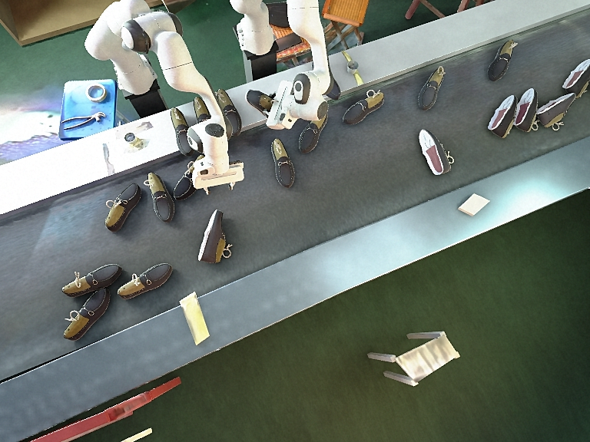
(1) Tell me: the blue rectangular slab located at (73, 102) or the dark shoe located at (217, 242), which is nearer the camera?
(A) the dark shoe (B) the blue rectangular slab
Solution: A
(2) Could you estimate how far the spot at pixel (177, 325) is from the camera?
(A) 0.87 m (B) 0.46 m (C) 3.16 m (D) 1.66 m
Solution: D
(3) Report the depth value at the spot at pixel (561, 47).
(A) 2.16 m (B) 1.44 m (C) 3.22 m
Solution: A
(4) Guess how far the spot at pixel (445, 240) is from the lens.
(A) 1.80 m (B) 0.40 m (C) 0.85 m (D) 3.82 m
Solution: A
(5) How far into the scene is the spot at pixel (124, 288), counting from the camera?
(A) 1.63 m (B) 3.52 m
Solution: A
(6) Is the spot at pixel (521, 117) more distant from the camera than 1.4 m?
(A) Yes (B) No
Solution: A
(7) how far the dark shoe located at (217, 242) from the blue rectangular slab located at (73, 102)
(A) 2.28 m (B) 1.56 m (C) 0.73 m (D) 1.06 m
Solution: D
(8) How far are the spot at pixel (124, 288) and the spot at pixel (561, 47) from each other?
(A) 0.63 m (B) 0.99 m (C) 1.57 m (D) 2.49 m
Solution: D
